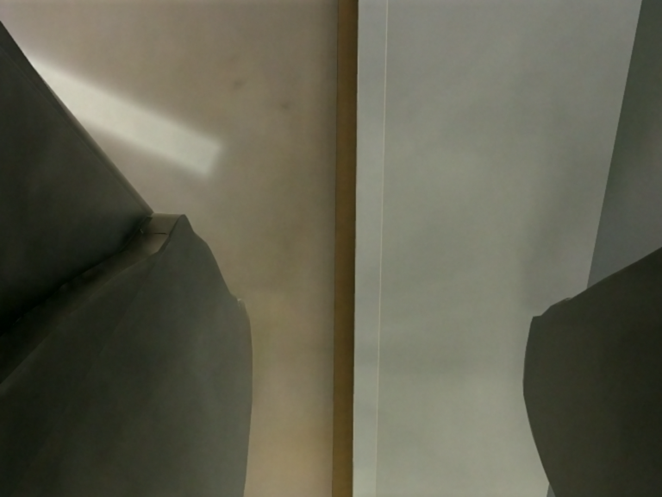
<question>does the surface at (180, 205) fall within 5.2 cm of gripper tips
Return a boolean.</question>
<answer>true</answer>
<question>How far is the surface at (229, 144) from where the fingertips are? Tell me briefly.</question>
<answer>The surface at (229, 144) sits 28 mm from the gripper's fingertips.</answer>
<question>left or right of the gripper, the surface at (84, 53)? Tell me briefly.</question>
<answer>In this image, the surface at (84, 53) sits on the gripper's left.</answer>
